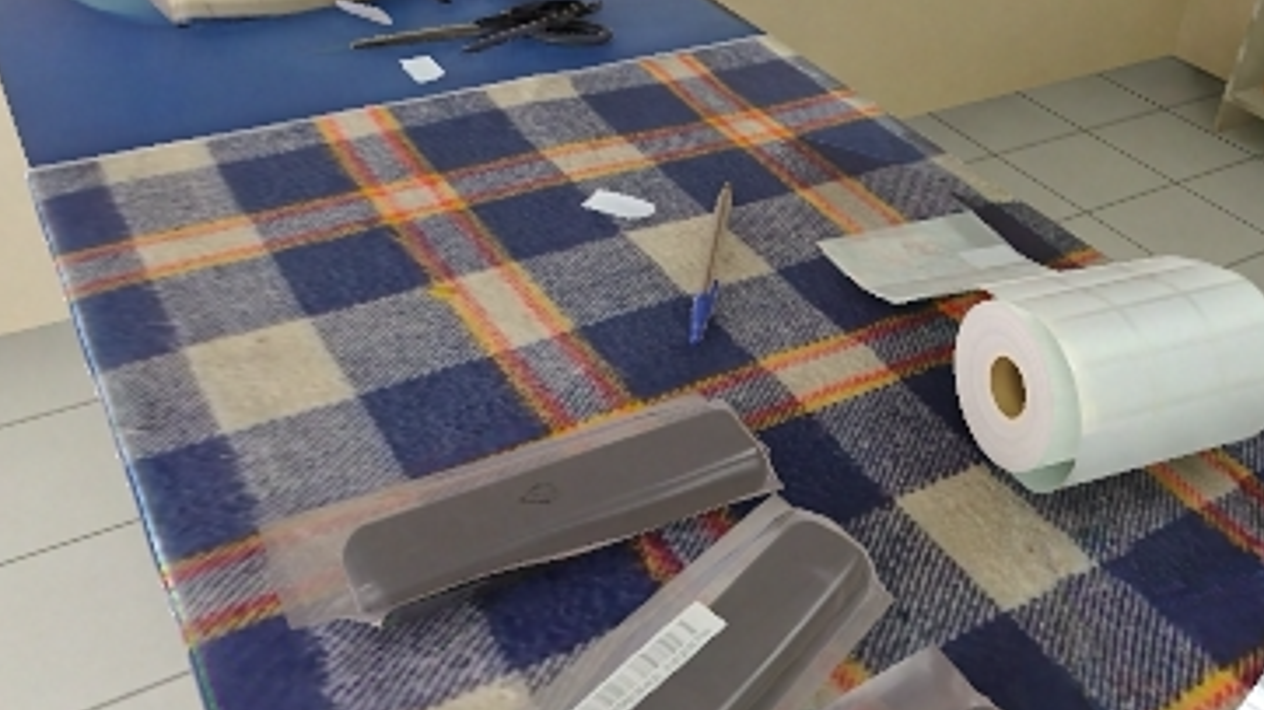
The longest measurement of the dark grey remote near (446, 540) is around 193 mm.
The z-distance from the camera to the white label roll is 456 mm.
